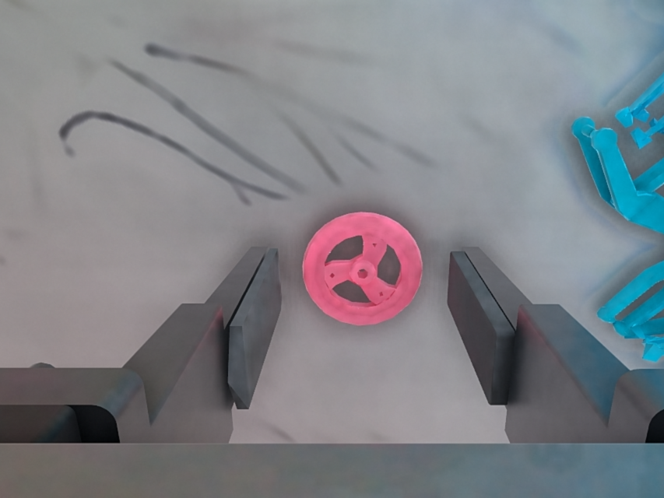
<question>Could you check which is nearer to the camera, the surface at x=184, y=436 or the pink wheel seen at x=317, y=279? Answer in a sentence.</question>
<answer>Between the surface at x=184, y=436 and the pink wheel seen at x=317, y=279, the lens is nearest to the surface at x=184, y=436.</answer>
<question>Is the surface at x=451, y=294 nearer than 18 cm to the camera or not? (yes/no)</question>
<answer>yes</answer>
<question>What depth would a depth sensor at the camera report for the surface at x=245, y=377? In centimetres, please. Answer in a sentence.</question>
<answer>The distance from the camera to the surface at x=245, y=377 comes out to 8.5 cm.</answer>
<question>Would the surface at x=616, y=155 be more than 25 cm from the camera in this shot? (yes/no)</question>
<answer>no</answer>
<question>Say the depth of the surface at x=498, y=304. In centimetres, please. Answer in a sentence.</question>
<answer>The distance from the camera to the surface at x=498, y=304 comes out to 8.9 cm.</answer>
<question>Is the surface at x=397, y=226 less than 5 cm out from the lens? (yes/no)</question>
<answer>no</answer>
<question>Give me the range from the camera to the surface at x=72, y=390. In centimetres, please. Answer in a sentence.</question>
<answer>The surface at x=72, y=390 lies at roughly 4.7 cm from the camera.</answer>
